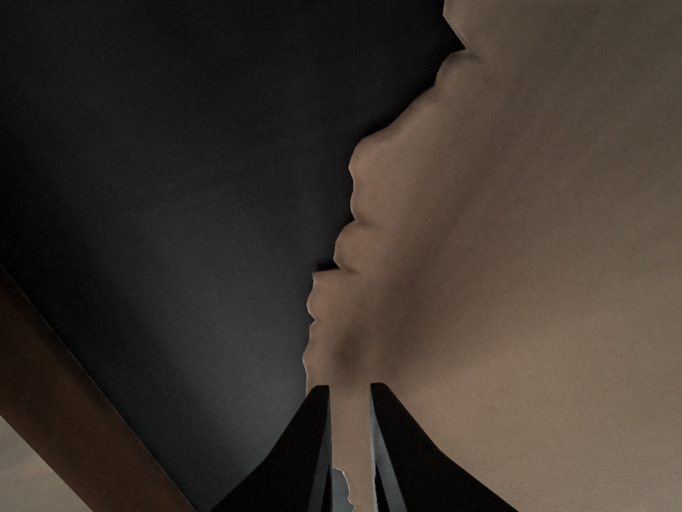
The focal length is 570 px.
For the TCP to reach the surface at (215, 383), what translation is needed in the TCP frame, in inches? -> Left 1.1 inches, up 0.1 inches and forward 0.2 inches.
What's the depth of the surface at (677, 466) in this frame, in inches? -> Around 5.4 inches.
Is my end effector aligned on the surface at (677, 466) inside 2 inches? -> Nope.
